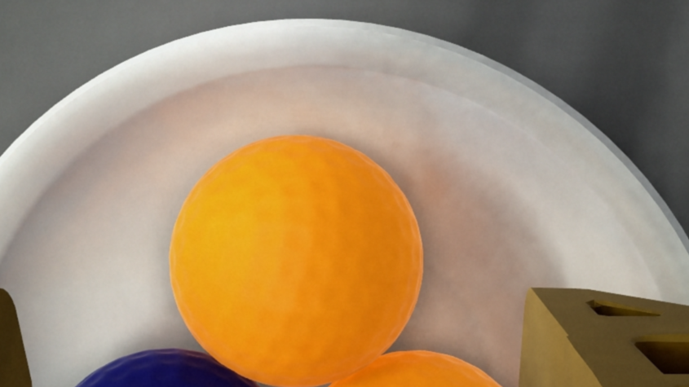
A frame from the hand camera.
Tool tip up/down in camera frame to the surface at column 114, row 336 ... Down.
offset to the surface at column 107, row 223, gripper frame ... 1.3in left / 0.9in down / 2.4in forward.
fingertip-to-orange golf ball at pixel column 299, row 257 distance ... 1.6in.
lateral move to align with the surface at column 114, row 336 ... 1.4in left.
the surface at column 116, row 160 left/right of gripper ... Left.
